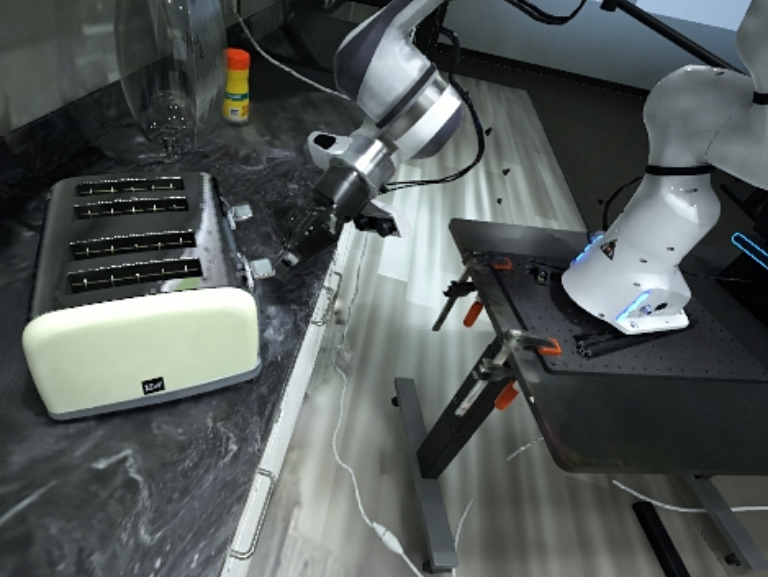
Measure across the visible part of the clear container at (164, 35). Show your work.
Actual size ~ 23.9 cm
Edge pixels: (116, 61), (229, 51)
Size in the image = sqrt((229 - 116)**2 + (61 - 51)**2) = 113 px
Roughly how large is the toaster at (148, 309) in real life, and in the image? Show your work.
Actual size ~ 30.0 cm
Edge pixels: (126, 174), (163, 401)
Size in the image = sqrt((163 - 126)**2 + (401 - 174)**2) = 230 px
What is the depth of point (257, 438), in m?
0.502
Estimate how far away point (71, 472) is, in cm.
44.5
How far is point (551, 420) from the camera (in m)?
0.626
